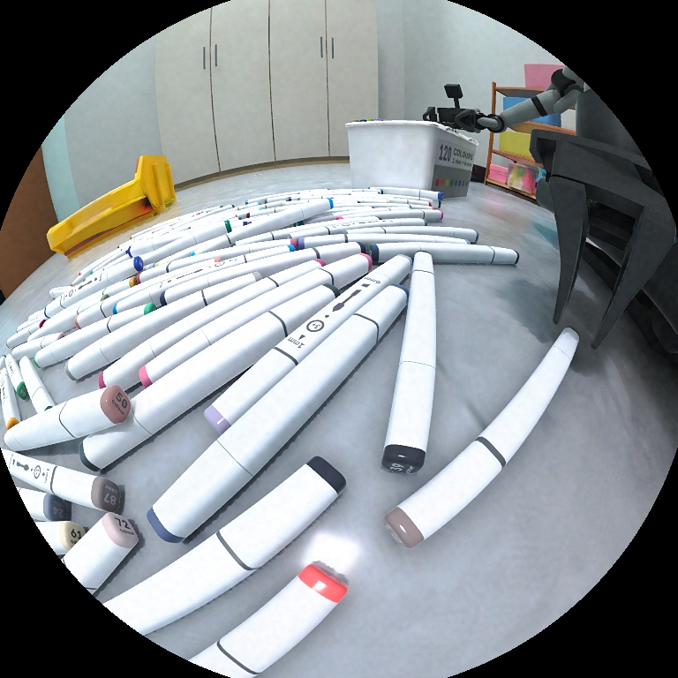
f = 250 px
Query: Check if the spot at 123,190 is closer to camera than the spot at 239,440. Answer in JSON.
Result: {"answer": false}
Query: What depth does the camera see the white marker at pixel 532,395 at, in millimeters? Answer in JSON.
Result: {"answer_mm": 72}
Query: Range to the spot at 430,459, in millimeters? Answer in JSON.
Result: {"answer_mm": 74}
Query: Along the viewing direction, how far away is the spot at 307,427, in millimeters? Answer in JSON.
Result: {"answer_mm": 85}
